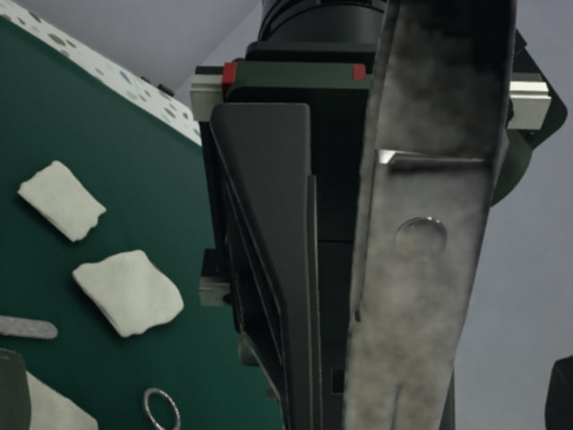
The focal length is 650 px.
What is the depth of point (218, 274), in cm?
20.7
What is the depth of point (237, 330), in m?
0.21
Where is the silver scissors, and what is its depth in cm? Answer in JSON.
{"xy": [408, 372], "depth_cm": 7.3}
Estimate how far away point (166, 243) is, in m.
0.49
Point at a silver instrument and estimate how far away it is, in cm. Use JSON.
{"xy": [40, 328], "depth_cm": 31.6}
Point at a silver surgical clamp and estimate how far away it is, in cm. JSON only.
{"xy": [166, 396], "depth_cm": 35.5}
